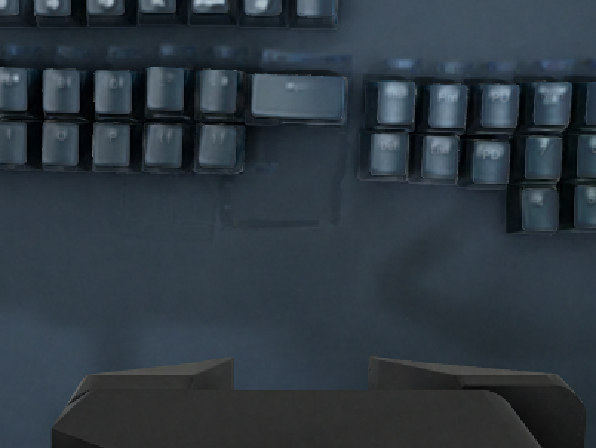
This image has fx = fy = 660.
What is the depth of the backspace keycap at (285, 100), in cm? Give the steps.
True size ~ 3.6 cm
Opposite edges: (244, 99), (348, 102)
Size in the image = sqrt((348 - 244)**2 + (102 - 99)**2) = 104 px
Distance from the camera = focal length * true size / size in the image = 660 * 3.6 / 104 = 22.8 cm
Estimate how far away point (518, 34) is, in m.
0.238
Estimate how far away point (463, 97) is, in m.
0.228
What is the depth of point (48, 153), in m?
0.230
